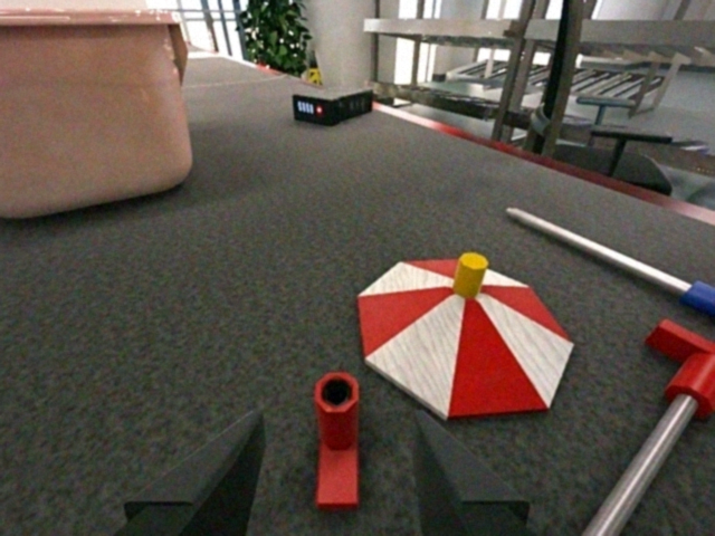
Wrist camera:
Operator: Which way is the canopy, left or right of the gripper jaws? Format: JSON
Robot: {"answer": "right"}
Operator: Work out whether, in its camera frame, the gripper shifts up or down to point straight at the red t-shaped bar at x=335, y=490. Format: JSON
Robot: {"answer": "down"}
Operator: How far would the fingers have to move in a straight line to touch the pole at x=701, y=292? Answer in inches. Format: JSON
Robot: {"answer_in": 9.4}
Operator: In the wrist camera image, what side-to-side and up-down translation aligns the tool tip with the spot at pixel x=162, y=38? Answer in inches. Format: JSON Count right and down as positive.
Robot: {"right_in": -6.0, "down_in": -6.7}
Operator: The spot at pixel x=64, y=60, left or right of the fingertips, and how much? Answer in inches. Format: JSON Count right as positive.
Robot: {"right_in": -7.9}
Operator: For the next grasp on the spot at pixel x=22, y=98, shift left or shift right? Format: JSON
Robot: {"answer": "left"}
